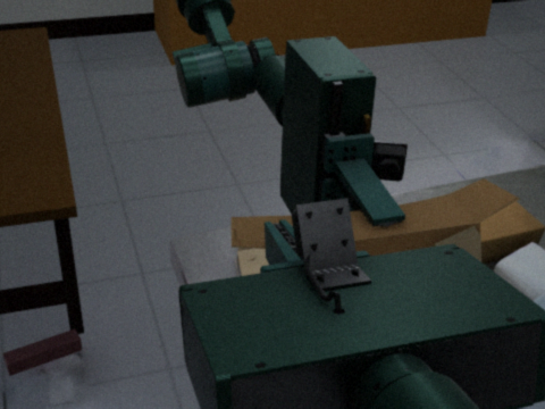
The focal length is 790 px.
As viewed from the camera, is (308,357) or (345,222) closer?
(308,357)

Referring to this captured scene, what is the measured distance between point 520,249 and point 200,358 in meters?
0.885

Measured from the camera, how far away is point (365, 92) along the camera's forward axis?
0.597 metres

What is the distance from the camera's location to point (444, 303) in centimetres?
35.6

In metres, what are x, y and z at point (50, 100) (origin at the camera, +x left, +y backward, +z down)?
(0.633, -2.237, -0.296)

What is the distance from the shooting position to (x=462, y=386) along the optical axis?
34.0 centimetres

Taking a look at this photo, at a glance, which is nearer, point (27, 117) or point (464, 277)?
point (464, 277)

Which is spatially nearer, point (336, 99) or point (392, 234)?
point (392, 234)

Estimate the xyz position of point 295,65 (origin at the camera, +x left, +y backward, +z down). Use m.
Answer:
(-0.019, -0.635, -0.112)

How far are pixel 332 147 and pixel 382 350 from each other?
29.3 centimetres

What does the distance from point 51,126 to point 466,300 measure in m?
1.894

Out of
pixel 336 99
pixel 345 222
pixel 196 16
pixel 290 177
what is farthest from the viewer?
pixel 196 16

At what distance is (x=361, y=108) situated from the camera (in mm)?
604

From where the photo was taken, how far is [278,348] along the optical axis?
324mm

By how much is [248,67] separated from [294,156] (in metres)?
0.145

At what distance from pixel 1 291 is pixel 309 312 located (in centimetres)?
178.1

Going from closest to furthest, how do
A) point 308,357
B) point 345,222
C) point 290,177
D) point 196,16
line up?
point 308,357
point 345,222
point 290,177
point 196,16

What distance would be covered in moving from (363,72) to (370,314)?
291 millimetres

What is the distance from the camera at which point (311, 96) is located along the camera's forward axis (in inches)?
23.91

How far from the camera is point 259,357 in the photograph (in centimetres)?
31.8

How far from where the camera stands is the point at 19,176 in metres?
1.892

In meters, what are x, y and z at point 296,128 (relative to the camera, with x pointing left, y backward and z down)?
(-0.020, -0.654, -0.063)

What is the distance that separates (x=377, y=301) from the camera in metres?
0.360
